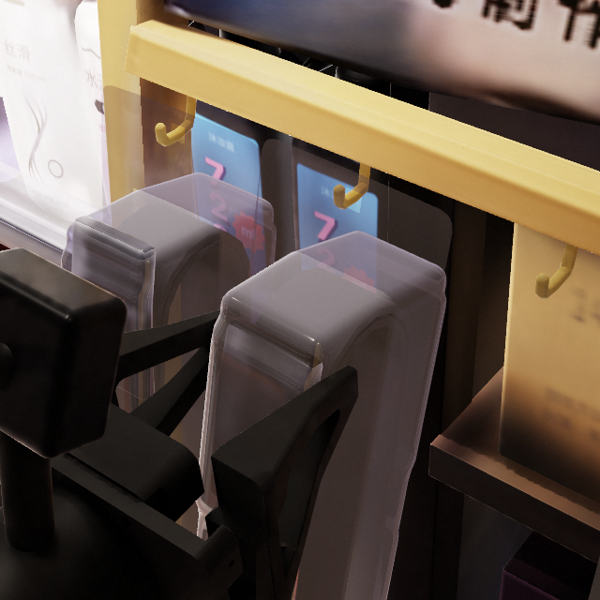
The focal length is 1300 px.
How far apart are the spot at pixel [8, 164] and the spot at pixel [546, 562] in real space, point to point? Roughly is fine. 48 cm.
How far apart are the yellow display rack at [521, 173] and the spot at pixel [54, 110] in real space, point to point? Roughly is fine. 49 cm.
How far apart are the spot at pixel [391, 111] and the spot at pixel [537, 298] in real space, point to point? Roughly is fine. 21 cm.
How far apart are the spot at pixel [562, 25] and the spot at pixel [67, 486] in real space, point to point? Roughly is fine. 23 cm.
What margin of depth does the spot at pixel [54, 110] have over the yellow display rack at [521, 173]? Roughly is fine. 42 cm.
Does the spot at pixel [391, 111] appear deeper in the image than the spot at pixel [546, 562]? (yes/no) No.
